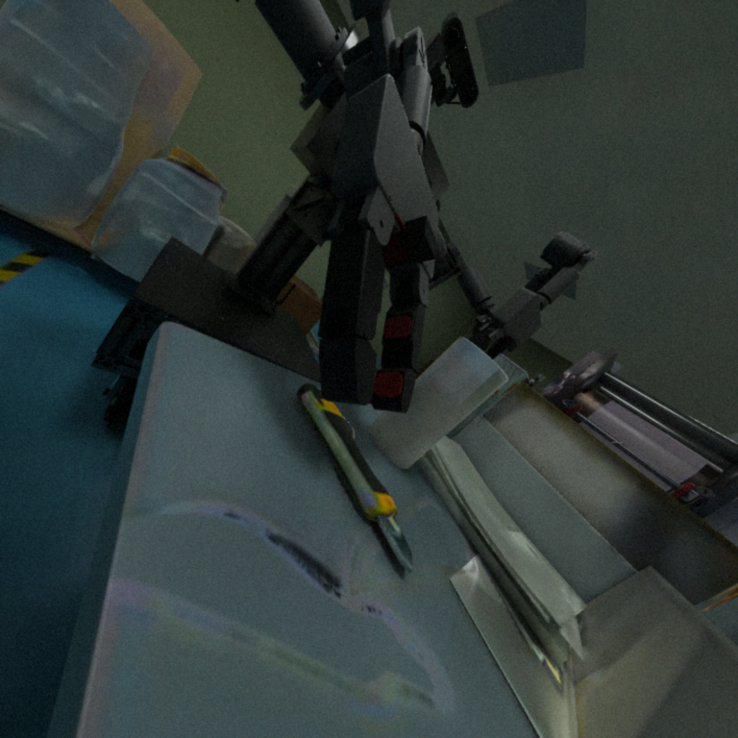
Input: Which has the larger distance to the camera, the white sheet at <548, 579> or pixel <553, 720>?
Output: the white sheet at <548, 579>
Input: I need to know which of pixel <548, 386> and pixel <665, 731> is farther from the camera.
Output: pixel <548, 386>
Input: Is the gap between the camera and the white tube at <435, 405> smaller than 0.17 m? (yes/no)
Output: no
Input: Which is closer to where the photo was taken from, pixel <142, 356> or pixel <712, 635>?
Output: pixel <712, 635>
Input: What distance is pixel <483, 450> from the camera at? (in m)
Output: 0.518 m
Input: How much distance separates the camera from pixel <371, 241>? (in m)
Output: 0.203 m
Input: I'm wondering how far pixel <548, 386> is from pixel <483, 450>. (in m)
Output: 0.766 m
